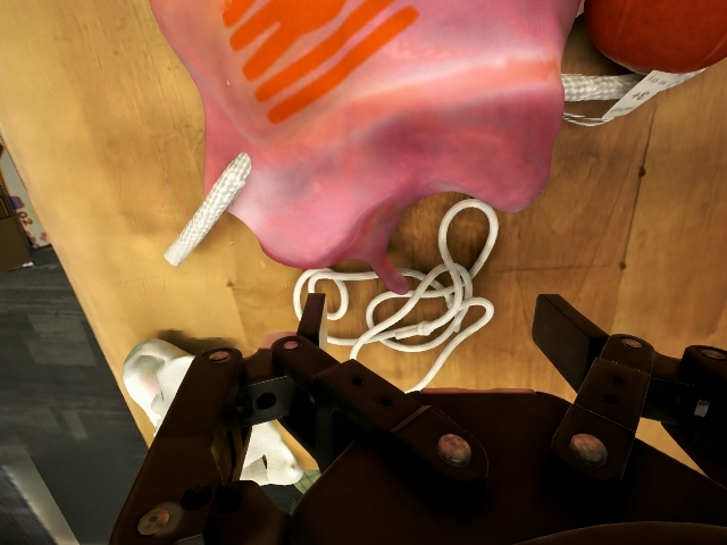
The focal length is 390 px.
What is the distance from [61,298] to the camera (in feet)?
4.772

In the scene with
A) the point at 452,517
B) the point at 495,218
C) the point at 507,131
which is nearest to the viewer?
the point at 452,517

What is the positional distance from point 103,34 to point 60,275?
58.91 inches

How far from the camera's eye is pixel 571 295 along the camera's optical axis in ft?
0.981

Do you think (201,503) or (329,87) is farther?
(329,87)

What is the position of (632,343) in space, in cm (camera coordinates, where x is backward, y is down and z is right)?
(-11.3, 2.1, 7.8)

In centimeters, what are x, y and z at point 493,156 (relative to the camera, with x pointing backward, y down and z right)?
(-18.8, -5.7, 6.3)

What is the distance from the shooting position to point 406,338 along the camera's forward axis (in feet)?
1.086

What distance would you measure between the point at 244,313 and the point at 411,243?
15.7 cm

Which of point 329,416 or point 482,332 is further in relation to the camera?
point 482,332

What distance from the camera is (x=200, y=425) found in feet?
0.271

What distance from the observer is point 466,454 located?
0.229ft

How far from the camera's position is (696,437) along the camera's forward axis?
0.105 metres

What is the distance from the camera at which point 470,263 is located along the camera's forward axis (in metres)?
0.296

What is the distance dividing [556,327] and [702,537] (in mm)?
113

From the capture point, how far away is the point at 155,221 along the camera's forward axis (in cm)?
30.6

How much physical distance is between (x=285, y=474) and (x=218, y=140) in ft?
1.105

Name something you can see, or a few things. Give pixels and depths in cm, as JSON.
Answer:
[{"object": "thin white cord", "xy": [457, 303], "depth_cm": 27.0}, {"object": "white rope", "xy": [225, 195], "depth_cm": 23.6}]
